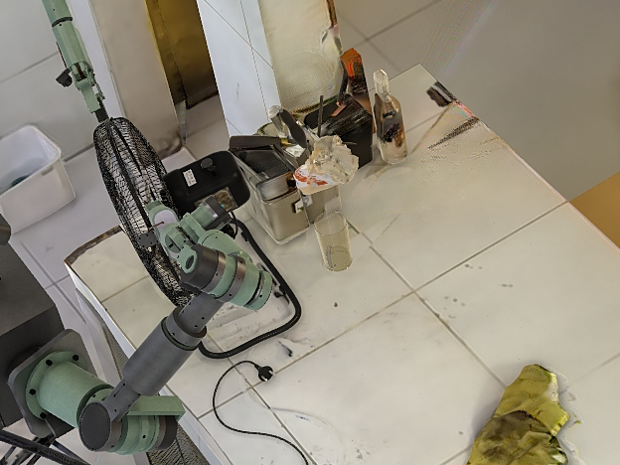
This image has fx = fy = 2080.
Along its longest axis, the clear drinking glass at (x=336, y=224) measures 0.4 feet.
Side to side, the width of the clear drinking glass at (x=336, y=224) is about 0.2 feet.
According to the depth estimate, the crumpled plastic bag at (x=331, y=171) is 14.0 feet from the camera.
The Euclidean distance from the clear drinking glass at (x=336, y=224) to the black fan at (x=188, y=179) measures 1.2 feet.
